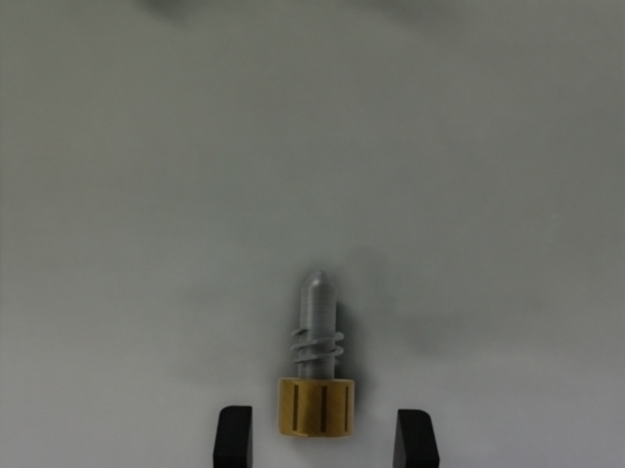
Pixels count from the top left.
* **depth of the gap screw seen at (330, 404):** 189 millimetres.
* **measured depth of the surface at (91, 238):** 202 millimetres.
* **the gap screw seen at (330, 404) distance from the surface at (541, 281):** 87 millimetres.
* **measured depth of the surface at (428, 333):** 221 millimetres.
